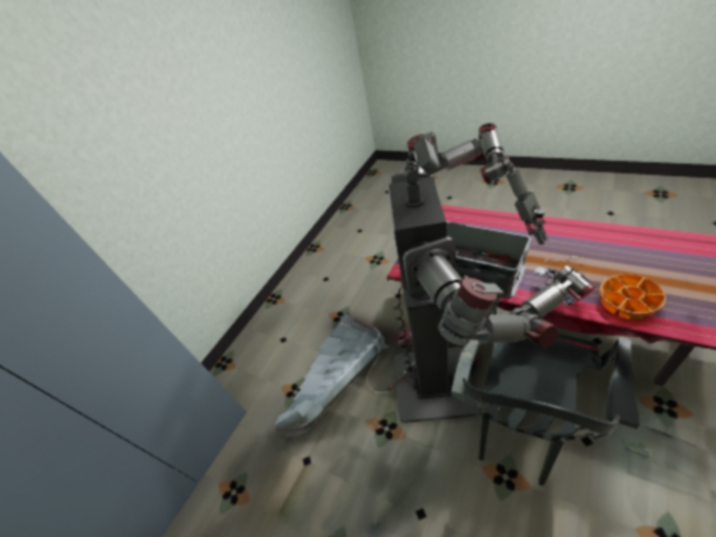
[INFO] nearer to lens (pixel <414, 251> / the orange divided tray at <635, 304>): pixel <414, 251>
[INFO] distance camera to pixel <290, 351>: 2.43 m
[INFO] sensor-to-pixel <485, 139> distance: 1.51 m
